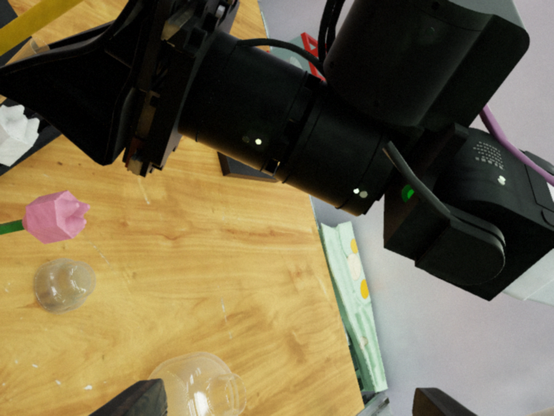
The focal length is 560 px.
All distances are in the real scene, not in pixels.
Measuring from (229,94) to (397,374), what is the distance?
0.722 metres

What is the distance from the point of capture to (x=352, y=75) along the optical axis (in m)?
0.246

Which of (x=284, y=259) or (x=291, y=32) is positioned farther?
(x=291, y=32)

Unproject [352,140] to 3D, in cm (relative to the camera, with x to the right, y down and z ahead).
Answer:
(3.6, -3.2, 27.0)

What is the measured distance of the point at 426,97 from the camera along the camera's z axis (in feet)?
0.809

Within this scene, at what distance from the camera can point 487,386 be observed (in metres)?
0.817

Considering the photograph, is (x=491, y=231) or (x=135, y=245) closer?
(x=491, y=231)

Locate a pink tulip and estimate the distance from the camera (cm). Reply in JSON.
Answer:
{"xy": [52, 220], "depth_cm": 23.8}

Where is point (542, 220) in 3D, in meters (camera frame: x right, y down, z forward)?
(0.129, 0.006, 0.273)

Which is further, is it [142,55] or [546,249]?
[546,249]

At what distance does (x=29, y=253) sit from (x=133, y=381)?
0.424 ft

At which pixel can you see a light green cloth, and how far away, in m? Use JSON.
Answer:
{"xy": [333, 250], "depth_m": 0.860}

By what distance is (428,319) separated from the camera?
33.89 inches

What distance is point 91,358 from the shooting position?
16.23 inches

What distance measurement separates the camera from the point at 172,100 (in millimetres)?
259

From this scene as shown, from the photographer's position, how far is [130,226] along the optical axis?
49.2 cm

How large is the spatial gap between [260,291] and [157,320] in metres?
0.183

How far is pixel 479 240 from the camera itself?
0.863ft
